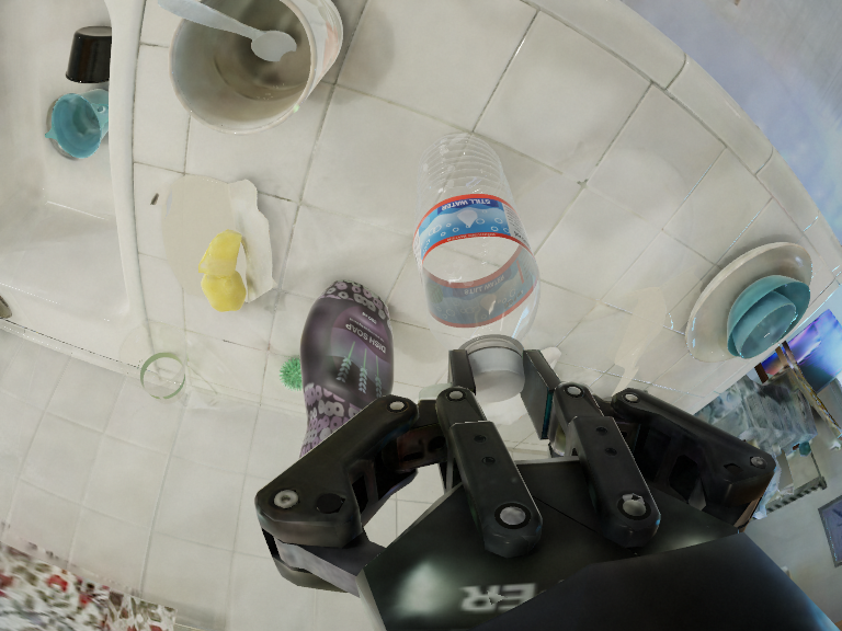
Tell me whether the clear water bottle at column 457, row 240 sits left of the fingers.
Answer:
yes
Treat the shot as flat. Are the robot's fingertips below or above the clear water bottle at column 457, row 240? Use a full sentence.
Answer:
In the shot, the robot's fingertips are below the clear water bottle at column 457, row 240.
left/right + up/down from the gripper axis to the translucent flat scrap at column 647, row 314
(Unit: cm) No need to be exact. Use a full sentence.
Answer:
In the end effector's frame, pointing the fingers straight at the translucent flat scrap at column 647, row 314 calls for a shift of 25 cm right and 6 cm down.
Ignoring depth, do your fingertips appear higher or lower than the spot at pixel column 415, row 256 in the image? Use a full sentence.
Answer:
The fingertips are lower in the image.
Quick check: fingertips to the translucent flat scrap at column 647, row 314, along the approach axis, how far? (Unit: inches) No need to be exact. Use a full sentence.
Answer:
The along-axis distance from the fingertips to the translucent flat scrap at column 647, row 314 works out to 11 in.
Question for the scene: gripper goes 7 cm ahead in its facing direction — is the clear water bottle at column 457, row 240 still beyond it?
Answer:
no
